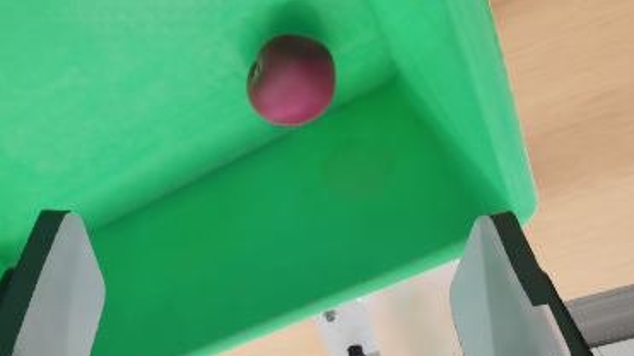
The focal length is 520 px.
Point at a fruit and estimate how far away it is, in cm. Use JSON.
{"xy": [279, 89], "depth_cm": 28.5}
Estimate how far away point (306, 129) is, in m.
0.364
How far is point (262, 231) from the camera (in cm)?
34.0
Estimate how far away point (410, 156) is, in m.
0.314
